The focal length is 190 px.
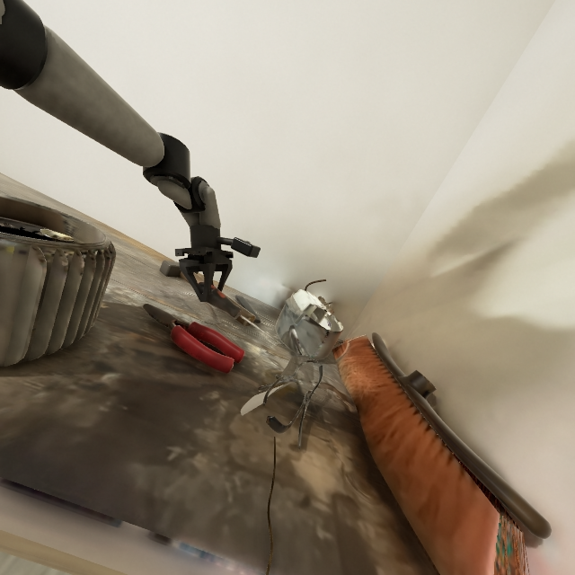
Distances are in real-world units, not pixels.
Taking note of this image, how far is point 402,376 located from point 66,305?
0.44 m

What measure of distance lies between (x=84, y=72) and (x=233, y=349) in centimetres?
34.0

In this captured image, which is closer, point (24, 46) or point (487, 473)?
point (24, 46)

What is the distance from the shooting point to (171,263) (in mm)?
513

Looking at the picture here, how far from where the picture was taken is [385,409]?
0.28 metres

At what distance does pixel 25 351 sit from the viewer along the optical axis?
0.18 m

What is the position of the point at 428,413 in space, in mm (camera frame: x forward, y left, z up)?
(249, -180, -162)

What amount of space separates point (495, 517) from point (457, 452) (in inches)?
1.85

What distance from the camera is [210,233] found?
37.0 centimetres

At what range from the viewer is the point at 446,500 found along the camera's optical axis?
0.18 m

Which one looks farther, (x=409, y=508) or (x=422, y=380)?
(x=422, y=380)

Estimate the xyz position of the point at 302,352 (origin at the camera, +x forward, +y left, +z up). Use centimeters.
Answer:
(43.6, -3.3, -14.6)

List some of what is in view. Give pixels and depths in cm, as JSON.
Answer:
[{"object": "red pliers", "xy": [215, 360], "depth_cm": 27.9}, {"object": "orange bristle brush", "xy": [434, 483], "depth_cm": 19.4}]

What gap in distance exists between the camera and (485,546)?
15.4cm

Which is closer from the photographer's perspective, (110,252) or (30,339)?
(30,339)

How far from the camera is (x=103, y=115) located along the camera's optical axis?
0.645 feet

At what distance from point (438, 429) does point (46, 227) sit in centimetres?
52.8

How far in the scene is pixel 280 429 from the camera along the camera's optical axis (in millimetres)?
201
